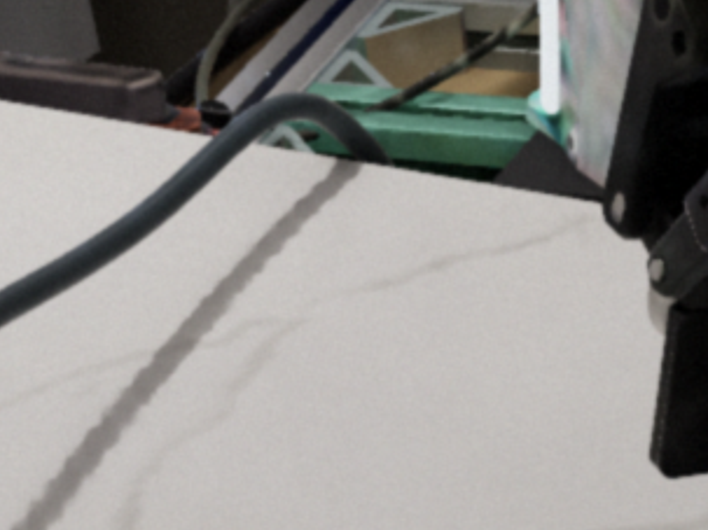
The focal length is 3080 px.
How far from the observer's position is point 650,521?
730 millimetres

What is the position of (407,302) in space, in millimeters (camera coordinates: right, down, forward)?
(15, 10, 843)

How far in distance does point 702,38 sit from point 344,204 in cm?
29.5

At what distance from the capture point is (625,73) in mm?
1202

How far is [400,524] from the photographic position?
741 millimetres

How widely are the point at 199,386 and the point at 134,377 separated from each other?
2.0 centimetres

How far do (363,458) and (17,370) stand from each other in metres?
0.113

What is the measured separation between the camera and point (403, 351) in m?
0.818

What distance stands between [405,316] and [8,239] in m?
0.136

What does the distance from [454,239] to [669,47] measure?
0.833 feet

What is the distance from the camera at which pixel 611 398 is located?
0.785 metres

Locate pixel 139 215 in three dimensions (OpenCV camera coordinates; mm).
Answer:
(-57, -13, 823)

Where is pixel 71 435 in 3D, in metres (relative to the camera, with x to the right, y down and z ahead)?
(-0.073, 0.044, 0.796)

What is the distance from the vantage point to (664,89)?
0.633m

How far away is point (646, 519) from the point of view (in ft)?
2.400

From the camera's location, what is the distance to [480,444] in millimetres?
771

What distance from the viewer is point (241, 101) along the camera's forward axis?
1356 mm
